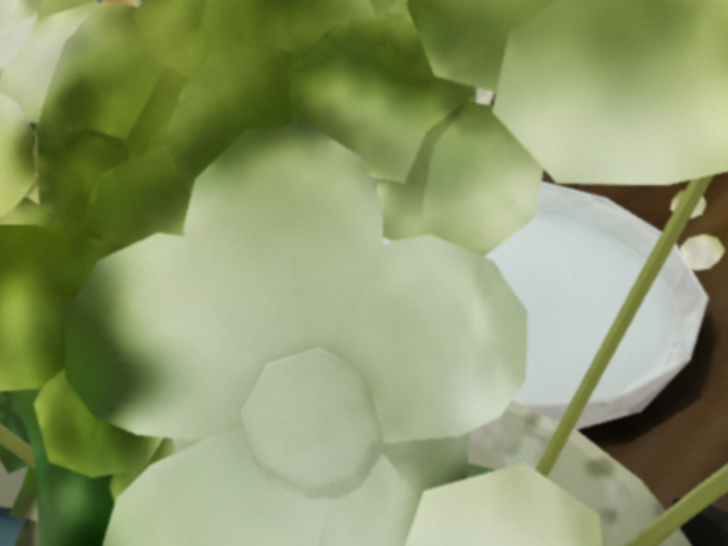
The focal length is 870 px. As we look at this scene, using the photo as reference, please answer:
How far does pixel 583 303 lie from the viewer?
26.3 cm

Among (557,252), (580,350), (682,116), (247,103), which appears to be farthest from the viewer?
(557,252)

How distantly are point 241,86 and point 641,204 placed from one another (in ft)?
0.94

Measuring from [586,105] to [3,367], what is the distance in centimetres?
3.3

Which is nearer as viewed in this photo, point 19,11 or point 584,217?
point 19,11

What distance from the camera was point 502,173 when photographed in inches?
1.54

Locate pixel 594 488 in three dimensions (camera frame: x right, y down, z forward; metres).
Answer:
(0.031, 0.029, 0.117)

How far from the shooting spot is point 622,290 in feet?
0.88

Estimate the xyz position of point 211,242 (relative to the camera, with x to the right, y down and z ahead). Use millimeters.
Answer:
(-7, -1, 39)

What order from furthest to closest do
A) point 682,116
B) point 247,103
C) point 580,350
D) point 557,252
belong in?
point 557,252
point 580,350
point 247,103
point 682,116

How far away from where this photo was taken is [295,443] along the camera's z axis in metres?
0.04

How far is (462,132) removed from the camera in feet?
0.13

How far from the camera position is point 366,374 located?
0.04m

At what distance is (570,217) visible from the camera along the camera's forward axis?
29.7cm

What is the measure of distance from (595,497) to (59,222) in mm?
87

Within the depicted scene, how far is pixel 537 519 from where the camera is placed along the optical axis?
0.91 inches

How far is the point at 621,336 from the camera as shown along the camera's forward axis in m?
0.08

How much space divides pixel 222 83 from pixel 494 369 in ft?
0.07

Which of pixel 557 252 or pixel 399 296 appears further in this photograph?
pixel 557 252

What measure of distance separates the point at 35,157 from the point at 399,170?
0.544 ft

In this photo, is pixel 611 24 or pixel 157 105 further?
pixel 157 105

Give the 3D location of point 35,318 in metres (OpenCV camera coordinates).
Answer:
(-0.016, 0.002, 0.044)

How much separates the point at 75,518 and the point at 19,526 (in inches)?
5.18
